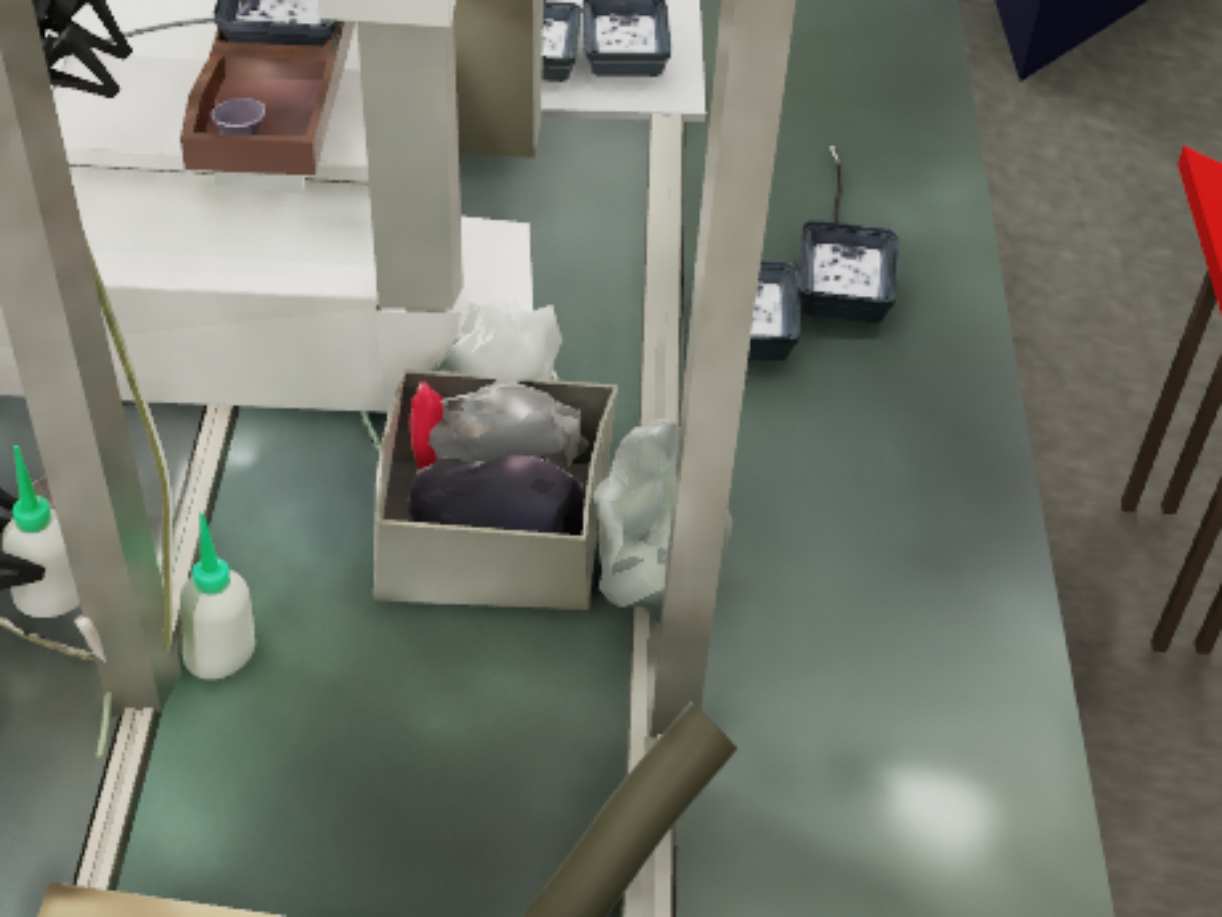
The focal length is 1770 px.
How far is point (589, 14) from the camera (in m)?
2.186
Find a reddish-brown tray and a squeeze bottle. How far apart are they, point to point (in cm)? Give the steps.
Reddish-brown tray: at (274, 75), depth ≈ 175.7 cm
Squeeze bottle: at (218, 640), depth ≈ 148.6 cm
Gap across the image ≈ 52.4 cm
Depth gap = 175.7 - 148.6 = 27.1 cm
Total distance = √(gap across the image² + depth gap²) = √(52.4² + 27.1²) = 59.0 cm
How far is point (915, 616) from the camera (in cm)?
163.1
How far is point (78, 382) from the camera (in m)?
1.217
